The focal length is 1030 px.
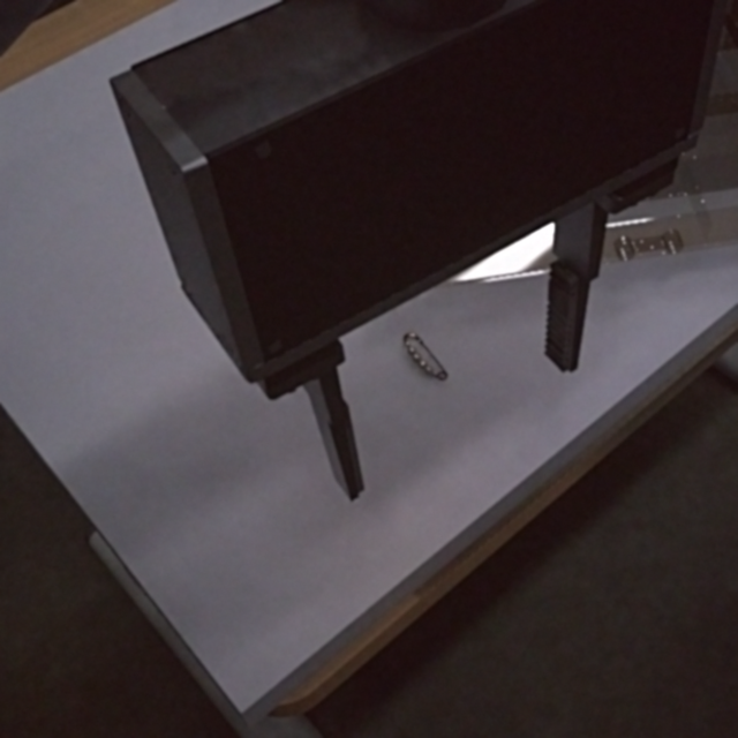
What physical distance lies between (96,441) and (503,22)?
381 millimetres

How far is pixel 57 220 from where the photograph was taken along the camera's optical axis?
66.7cm

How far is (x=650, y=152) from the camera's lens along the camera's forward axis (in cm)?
30.9

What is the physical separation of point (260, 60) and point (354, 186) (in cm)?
3.7

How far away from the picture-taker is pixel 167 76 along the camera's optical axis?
241 millimetres

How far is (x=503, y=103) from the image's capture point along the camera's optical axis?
0.26 metres

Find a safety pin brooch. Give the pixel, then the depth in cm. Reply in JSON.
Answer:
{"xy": [428, 369], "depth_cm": 55.9}

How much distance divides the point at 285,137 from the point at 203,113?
2.0 cm

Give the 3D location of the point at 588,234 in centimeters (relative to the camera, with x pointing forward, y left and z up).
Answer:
(34.4, -7.3, 4.5)

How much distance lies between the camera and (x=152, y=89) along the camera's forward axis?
238 mm

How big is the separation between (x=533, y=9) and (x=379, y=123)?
46mm

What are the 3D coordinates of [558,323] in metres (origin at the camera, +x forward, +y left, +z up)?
(0.386, -0.071, 0.017)

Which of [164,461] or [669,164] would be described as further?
[164,461]

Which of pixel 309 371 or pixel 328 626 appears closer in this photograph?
pixel 309 371

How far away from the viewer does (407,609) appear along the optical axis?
19.79 inches

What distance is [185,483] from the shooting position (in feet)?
1.75

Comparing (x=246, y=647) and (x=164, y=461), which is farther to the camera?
(x=164, y=461)

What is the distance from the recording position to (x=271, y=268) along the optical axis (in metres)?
0.25
